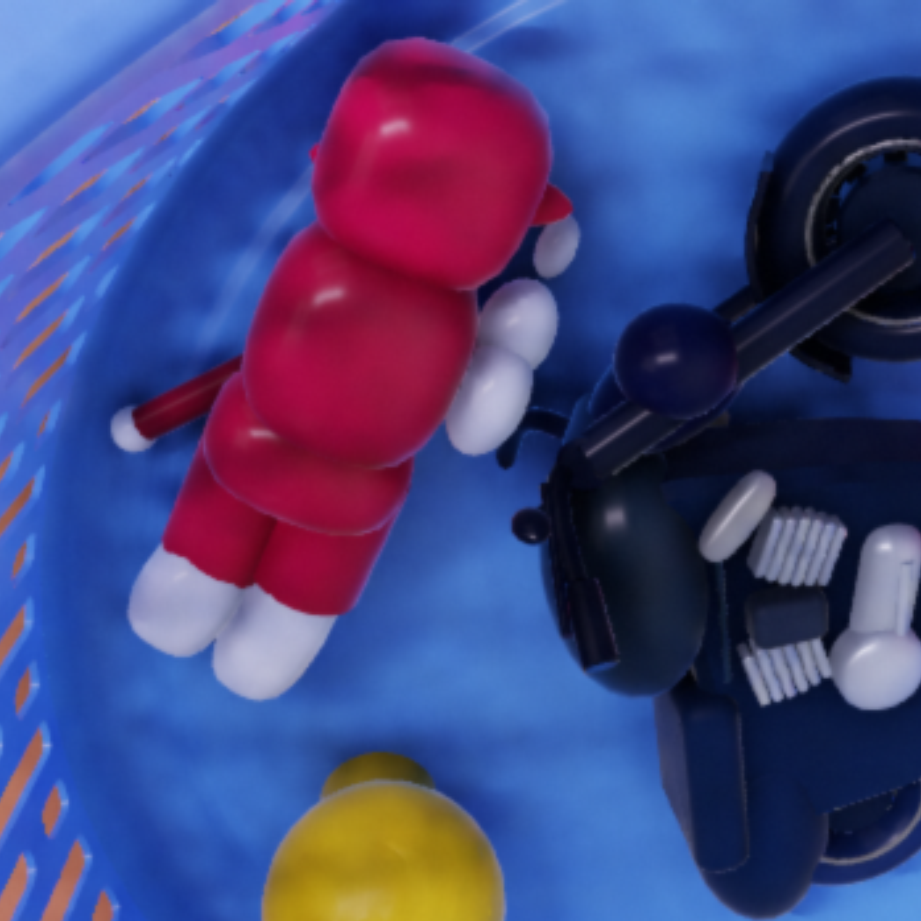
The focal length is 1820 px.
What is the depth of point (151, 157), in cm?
29.2
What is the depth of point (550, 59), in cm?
38.9
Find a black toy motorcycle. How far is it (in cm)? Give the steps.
Location: (814, 753)
Opposite edges: (693, 860), (806, 111)
Size in pixels = sqrt((806 - 693)^2 + (860 - 111)^2) = 757 px
True size ≈ 17.8 cm
Depth = focal length * true size / size in pixels = 1820 * 17.8 / 757 = 42.8 cm
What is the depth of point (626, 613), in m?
0.39
